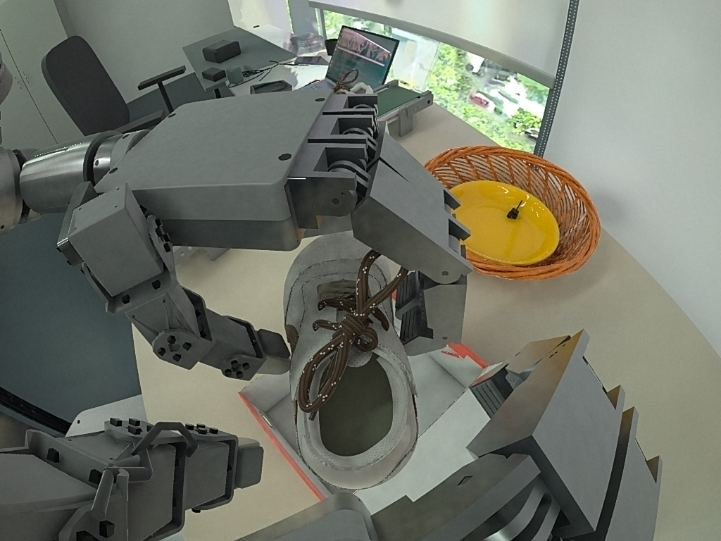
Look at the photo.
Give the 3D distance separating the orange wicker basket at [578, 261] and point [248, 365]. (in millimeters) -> Estimated: 434 millimeters.
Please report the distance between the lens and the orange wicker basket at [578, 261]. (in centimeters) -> 41.6 centimeters or so.
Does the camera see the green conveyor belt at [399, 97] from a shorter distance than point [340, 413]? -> No
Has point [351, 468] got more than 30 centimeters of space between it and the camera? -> No
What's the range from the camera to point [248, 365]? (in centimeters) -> It's 17.2 centimeters away.
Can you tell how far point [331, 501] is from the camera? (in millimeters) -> That's 58 millimeters.
